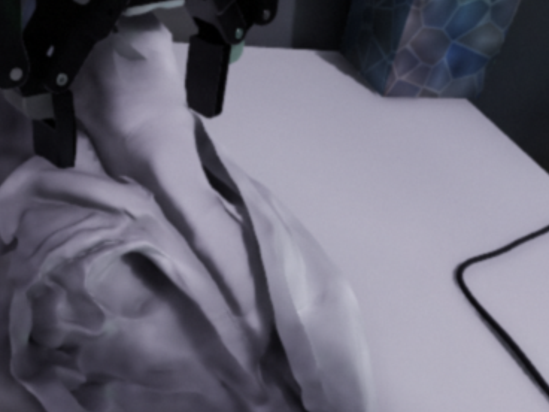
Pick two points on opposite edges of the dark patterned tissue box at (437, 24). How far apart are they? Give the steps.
Actual span ≈ 14.5 cm
Opposite edges: (352, 1), (502, 42)
Span in pixels = sqrt((502 - 352)^2 + (42 - 1)^2) = 156 px
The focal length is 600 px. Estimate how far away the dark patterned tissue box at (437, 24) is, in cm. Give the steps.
Distance = focal length * actual span / span in pixels = 600 * 14.5 / 156 = 55.8 cm
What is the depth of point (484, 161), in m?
0.487
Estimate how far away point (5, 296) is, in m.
0.223
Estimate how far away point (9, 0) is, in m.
0.193
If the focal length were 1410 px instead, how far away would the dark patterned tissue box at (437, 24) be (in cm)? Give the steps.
Distance = focal length * actual span / span in pixels = 1410 * 14.5 / 156 = 131.1 cm
